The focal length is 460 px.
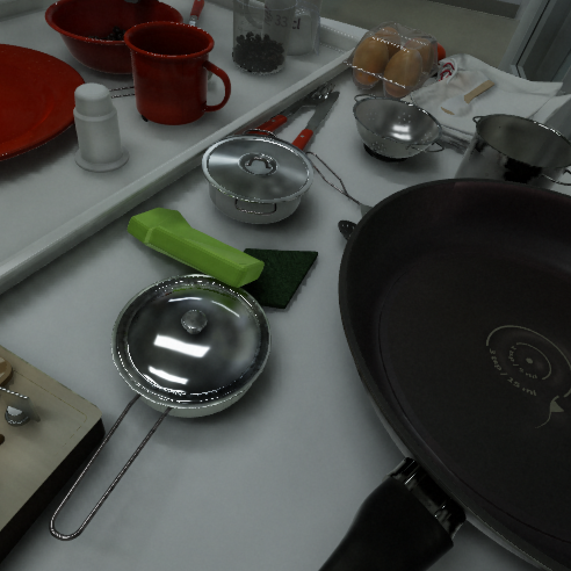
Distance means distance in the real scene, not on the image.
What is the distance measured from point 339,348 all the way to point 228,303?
89 millimetres

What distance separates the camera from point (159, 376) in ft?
0.897

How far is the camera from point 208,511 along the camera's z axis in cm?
26.1

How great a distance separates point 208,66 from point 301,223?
7.68 inches

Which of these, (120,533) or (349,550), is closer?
(349,550)

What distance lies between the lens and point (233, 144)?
16.46 inches

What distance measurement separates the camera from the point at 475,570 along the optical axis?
10.44 inches

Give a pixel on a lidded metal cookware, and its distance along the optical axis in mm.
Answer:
(281,168), 400 mm

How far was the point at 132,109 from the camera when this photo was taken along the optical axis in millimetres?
499

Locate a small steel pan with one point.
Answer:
(180, 410)

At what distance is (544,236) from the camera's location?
42.9cm

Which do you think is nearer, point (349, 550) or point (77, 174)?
point (349, 550)

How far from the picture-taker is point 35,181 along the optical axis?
1.309 ft

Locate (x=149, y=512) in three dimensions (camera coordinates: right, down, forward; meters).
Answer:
(-0.074, 0.119, 0.255)

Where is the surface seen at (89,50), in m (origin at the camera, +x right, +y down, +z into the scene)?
(-0.228, -0.274, 0.500)

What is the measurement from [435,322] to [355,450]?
0.405 feet

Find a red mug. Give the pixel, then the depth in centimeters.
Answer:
(168,101), 46.2 centimeters

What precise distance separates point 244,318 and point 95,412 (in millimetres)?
104

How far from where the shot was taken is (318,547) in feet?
0.850

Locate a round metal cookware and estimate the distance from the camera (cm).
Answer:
[196, 362], 27.9 cm
